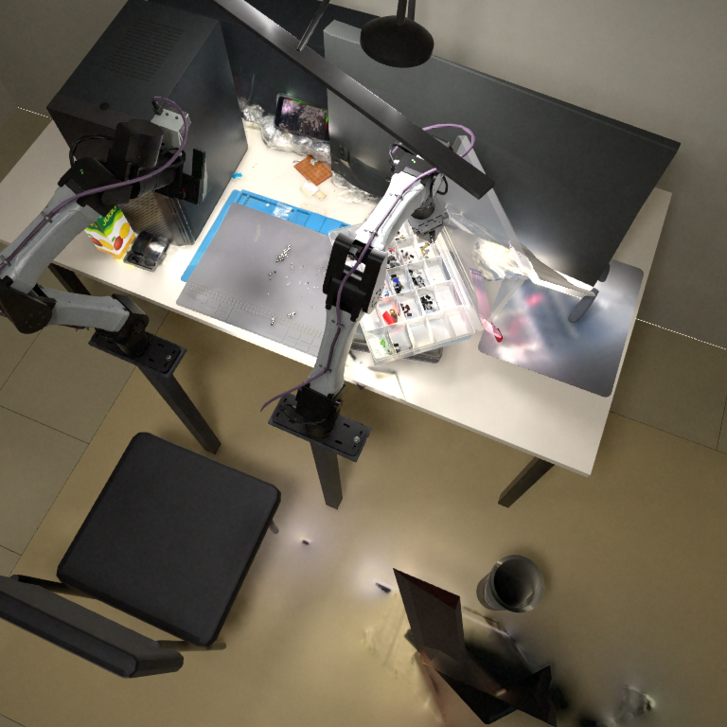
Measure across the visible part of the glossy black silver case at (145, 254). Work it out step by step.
Real size ≈ 8.9 cm
Edge pixels: (141, 268), (152, 234)
Size in the image = √((152 - 141)² + (268 - 234)²) = 36 px
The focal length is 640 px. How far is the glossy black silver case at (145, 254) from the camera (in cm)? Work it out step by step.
Distance from the camera = focal length × real size / size in the image = 640 × 8.9 / 36 = 158.2 cm
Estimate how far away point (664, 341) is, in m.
2.355
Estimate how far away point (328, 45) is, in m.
1.269
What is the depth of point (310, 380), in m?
1.214
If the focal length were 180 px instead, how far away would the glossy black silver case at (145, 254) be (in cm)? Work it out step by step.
Distance from the camera = focal length × real size / size in the image = 180 × 8.9 / 36 = 44.5 cm
